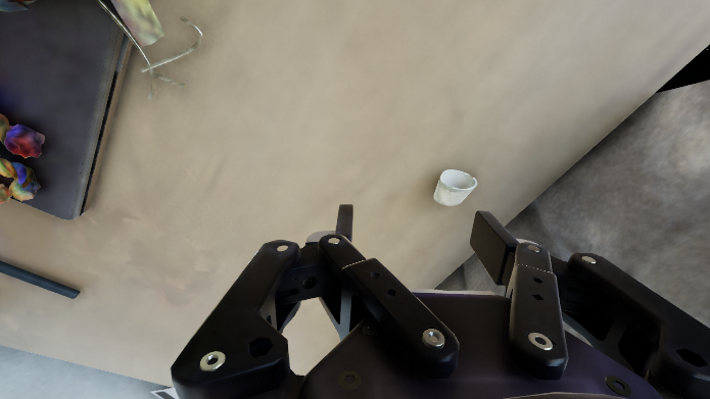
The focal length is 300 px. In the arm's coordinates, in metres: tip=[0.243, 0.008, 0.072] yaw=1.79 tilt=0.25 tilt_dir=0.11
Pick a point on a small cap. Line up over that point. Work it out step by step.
Small cap: pixel (446, 189)
Spot straight below the gripper: (401, 160)
Gap right in the image ≈ 0.031 m
Gap up in the image ≈ -0.007 m
Image right, in the arm's axes = (cos(yaw), sin(yaw)) = (cos(1.79), sin(1.79)) = (-0.217, 0.976)
Image up, in the arm's axes = (-sin(yaw), cos(yaw)) = (-0.976, -0.217)
Move = gap right × image right + gap up × image up = 0.031 × (-0.217, 0.976) + (-0.007) × (-0.976, -0.217) = (0.000, 0.032) m
Target = tip + move = (0.243, 0.008) + (0.000, 0.032) = (0.243, 0.040) m
Distance to move = √(0.000² + 0.032²) = 0.032 m
Lined up before the move (within 0.02 m)? 0.032 ≥ 0.02, so no
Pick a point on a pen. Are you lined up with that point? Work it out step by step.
Pen: pixel (34, 278)
Spot straight below the gripper: (401, 160)
Gap right in the image ≈ -0.349 m
Gap up in the image ≈ -0.155 m
Image right, in the arm's axes = (cos(yaw), sin(yaw)) = (cos(1.79), sin(1.79)) = (-0.217, 0.976)
Image up, in the arm's axes = (-sin(yaw), cos(yaw)) = (-0.976, -0.217)
Move = gap right × image right + gap up × image up = -0.349 × (-0.217, 0.976) + (-0.155) × (-0.976, -0.217) = (0.227, -0.307) m
Target = tip + move = (0.243, 0.008) + (0.227, -0.307) = (0.470, -0.299) m
Distance to move = √(0.227² + (-0.307)²) = 0.382 m
Lined up (within 0.02 m)? 0.382 ≥ 0.02, so no
